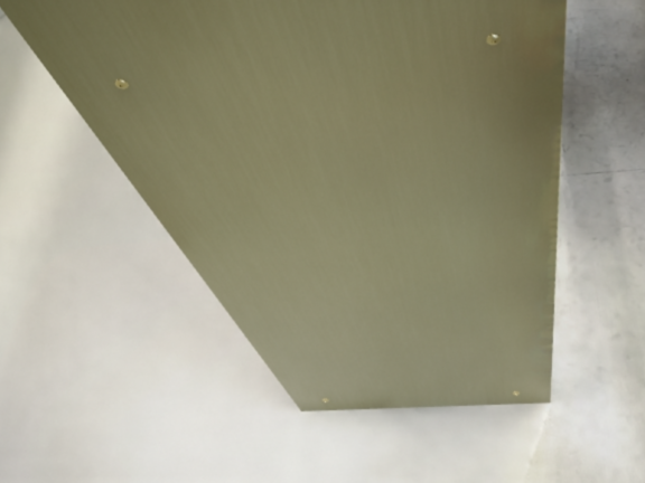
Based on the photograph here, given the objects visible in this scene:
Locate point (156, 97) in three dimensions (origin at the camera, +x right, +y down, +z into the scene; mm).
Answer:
(-131, -114, 622)

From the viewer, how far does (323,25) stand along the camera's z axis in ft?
1.792

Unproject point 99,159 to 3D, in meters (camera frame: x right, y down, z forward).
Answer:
(-0.462, -0.170, 1.634)

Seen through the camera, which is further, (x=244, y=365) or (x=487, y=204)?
(x=244, y=365)

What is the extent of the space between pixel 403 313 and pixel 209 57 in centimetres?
44.6

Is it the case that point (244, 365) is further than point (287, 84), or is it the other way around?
point (244, 365)

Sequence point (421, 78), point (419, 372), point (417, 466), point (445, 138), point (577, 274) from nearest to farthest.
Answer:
point (421, 78) < point (445, 138) < point (419, 372) < point (417, 466) < point (577, 274)

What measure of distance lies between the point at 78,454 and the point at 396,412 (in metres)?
0.526

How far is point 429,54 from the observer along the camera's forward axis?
56.3 cm

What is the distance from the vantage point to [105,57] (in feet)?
1.927

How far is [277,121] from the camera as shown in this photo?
2.092ft

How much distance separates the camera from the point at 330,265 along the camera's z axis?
0.834 m

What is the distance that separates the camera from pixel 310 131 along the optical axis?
646mm

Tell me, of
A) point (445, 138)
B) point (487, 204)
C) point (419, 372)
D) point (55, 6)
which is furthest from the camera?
point (419, 372)

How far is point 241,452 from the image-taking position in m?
1.224

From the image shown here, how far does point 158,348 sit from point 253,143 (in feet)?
2.552

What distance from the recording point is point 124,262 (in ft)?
4.842

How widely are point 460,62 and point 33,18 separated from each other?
1.006 feet

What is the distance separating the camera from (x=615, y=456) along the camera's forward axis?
3.571ft

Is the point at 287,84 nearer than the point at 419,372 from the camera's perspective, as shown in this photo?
Yes

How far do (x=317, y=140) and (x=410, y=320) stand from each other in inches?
13.87

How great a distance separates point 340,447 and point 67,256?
67.4 cm

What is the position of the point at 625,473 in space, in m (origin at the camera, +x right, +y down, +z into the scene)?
(0.423, 0.325, 1.074)
